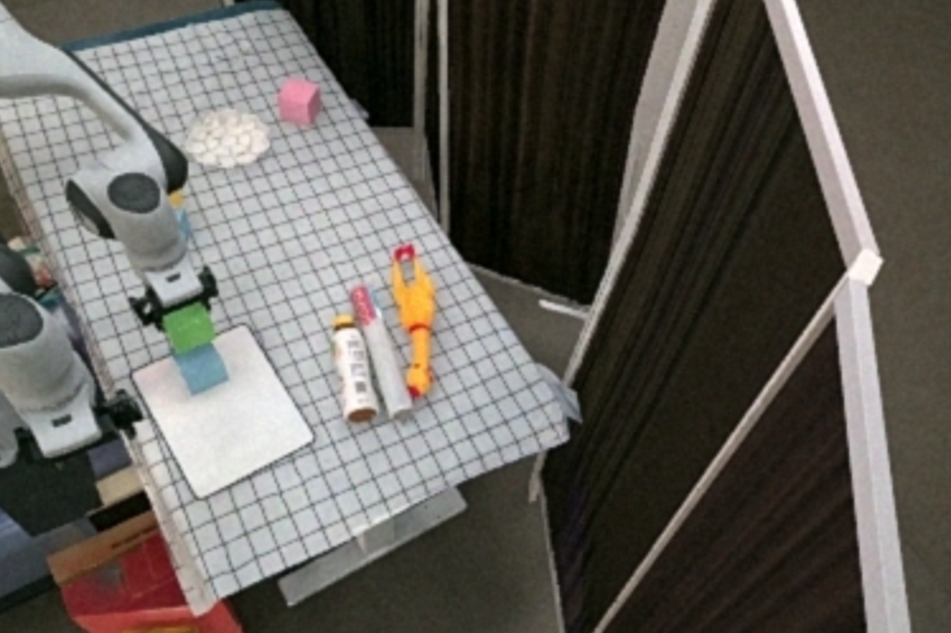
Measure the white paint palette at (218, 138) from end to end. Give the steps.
Real size ≈ 16.4 cm
Edges: (188, 138), (266, 138)
Size in pixels = 266 − 188 = 78 px
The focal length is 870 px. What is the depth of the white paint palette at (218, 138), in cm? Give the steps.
Distance from the camera = focal length × real size / size in pixels = 870 × 16.4 / 78 = 182.9 cm
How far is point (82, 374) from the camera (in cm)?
105.3
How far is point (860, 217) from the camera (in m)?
0.698
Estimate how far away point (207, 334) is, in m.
1.542
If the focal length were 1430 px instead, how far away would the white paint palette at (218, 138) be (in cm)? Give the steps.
Distance from the camera = focal length × real size / size in pixels = 1430 × 16.4 / 78 = 300.7 cm
